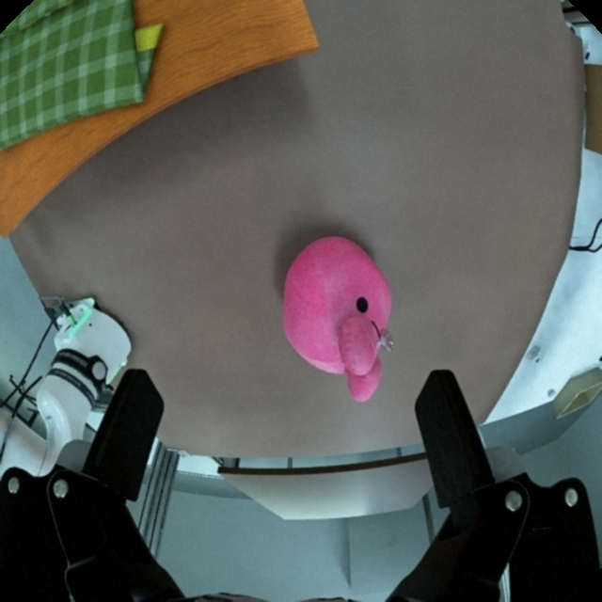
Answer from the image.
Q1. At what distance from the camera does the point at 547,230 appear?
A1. The camera is 36.4 centimetres from the point at 547,230.

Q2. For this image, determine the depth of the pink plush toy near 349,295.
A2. Somewhere near 32.1 centimetres.

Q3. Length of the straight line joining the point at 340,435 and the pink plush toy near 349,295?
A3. Straight line: 62.6 centimetres.

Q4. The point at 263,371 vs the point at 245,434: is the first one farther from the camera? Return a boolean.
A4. False

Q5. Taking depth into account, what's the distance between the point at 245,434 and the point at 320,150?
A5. I'd say 78.8 centimetres.

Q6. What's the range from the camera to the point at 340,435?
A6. About 77.9 centimetres from the camera.

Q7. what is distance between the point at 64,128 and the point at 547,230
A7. approx 76.6 centimetres

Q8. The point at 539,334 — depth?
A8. About 53.3 centimetres from the camera.

